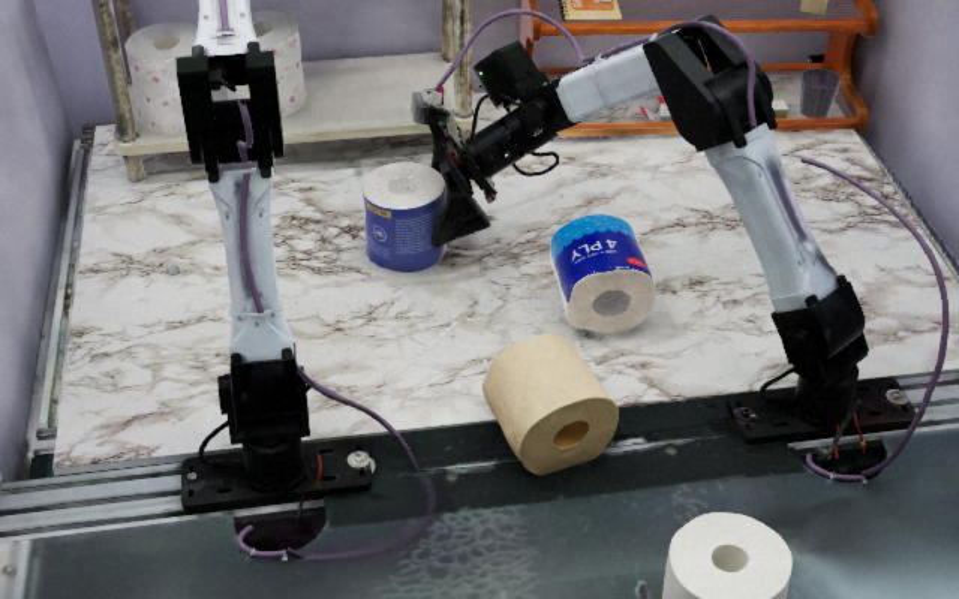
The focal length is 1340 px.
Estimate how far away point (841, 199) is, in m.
1.835
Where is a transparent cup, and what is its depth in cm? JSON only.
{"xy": [824, 86], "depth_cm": 198.5}
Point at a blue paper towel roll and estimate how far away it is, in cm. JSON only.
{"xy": [618, 274], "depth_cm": 156.0}
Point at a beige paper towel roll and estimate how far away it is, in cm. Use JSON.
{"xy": [526, 393], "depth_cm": 140.9}
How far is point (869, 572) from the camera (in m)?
1.338
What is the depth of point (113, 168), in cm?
190.2
